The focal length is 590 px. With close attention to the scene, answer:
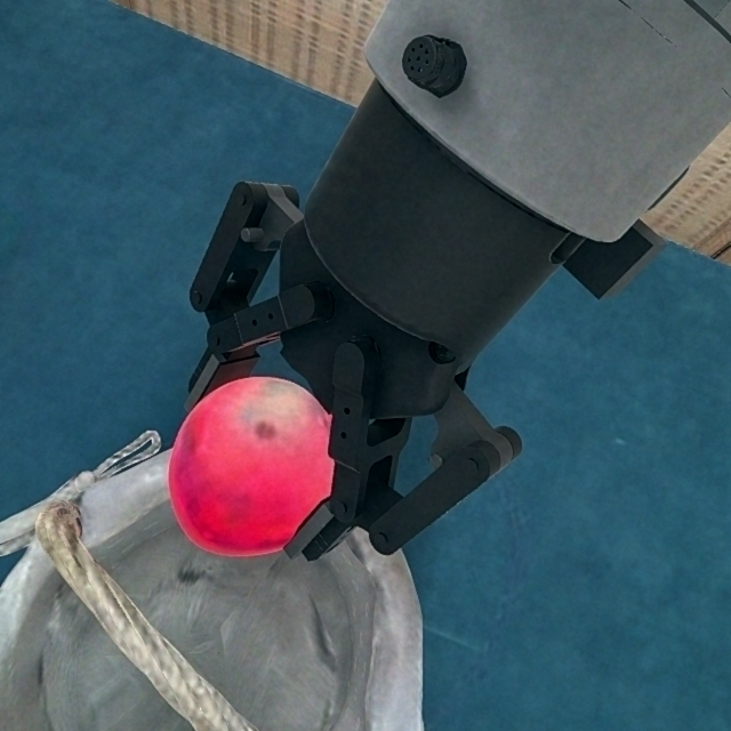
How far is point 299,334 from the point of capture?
8.31 inches

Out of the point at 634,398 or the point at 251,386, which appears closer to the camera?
the point at 251,386

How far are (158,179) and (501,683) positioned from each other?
48.3 centimetres

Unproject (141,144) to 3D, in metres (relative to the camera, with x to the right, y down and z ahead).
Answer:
(-0.201, -0.197, 0.528)

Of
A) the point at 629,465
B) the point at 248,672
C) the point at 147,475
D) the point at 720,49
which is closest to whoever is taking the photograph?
the point at 720,49

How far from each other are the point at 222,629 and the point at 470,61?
0.369 metres

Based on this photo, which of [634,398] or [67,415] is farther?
[634,398]

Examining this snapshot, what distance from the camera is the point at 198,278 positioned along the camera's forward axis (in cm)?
23.8

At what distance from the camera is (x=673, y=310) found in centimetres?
56.3

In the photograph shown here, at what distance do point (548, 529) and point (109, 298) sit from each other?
0.388 meters

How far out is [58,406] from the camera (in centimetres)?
42.8

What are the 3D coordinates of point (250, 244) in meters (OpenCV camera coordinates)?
(-0.045, -0.047, 0.231)

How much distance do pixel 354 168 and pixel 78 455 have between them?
0.349 metres

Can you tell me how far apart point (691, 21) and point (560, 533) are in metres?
0.408

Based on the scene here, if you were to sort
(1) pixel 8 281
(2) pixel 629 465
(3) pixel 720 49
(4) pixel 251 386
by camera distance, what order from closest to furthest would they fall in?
(3) pixel 720 49
(4) pixel 251 386
(1) pixel 8 281
(2) pixel 629 465

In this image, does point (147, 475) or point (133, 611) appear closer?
point (133, 611)

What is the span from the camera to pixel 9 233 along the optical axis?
473mm

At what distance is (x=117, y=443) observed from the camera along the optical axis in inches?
16.72

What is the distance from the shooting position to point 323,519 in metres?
0.221

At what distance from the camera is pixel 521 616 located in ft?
1.405

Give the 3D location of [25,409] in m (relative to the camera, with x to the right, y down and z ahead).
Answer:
(-0.243, 0.031, 0.423)

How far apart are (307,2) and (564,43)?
2.526ft

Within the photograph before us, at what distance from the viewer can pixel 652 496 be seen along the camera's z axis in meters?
0.484
